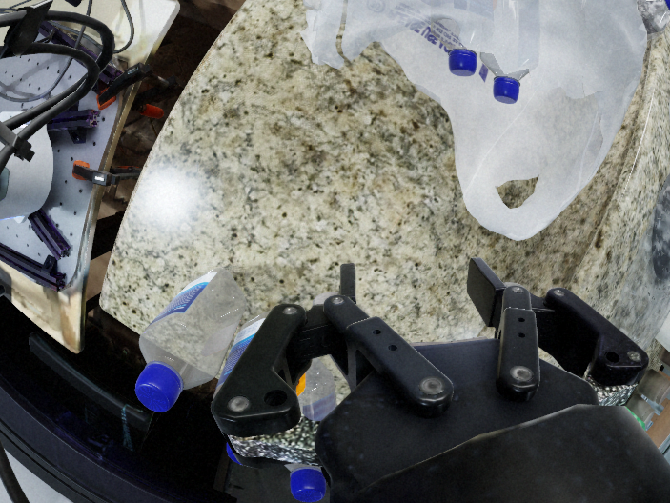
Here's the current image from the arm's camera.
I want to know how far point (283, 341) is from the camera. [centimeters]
Along the camera's viewing axis, point (283, 341) is 9.7 cm out.
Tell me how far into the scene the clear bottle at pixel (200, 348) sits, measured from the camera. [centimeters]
The clear bottle at pixel (200, 348) is at a depth of 20.5 cm.
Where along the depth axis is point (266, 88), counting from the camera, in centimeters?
From the viewpoint of this photo, point (266, 88) is 28.0 cm away.
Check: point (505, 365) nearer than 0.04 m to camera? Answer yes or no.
No
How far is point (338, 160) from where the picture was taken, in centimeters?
Point (338, 160) appears at a camera distance of 30.6 cm.
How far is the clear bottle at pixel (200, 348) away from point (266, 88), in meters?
Point (266, 88) lies at a distance from the clear bottle at pixel (200, 348) of about 0.256 m.
